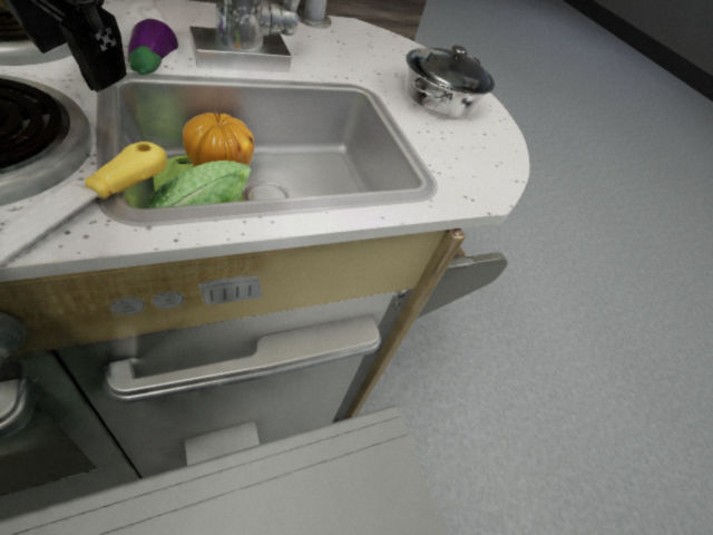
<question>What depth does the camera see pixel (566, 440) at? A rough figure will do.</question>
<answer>approximately 84 cm</answer>
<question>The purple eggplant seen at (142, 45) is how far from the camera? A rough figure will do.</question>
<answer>approximately 37 cm</answer>
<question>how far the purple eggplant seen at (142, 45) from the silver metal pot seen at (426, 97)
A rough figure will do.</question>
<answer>approximately 27 cm</answer>
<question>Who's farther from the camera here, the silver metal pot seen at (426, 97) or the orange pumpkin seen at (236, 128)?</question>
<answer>the silver metal pot</answer>
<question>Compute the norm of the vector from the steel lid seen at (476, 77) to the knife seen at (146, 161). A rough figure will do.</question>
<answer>approximately 32 cm</answer>
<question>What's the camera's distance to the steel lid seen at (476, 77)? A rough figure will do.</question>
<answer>approximately 42 cm</answer>
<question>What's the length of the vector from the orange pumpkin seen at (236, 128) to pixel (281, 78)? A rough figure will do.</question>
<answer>approximately 9 cm</answer>
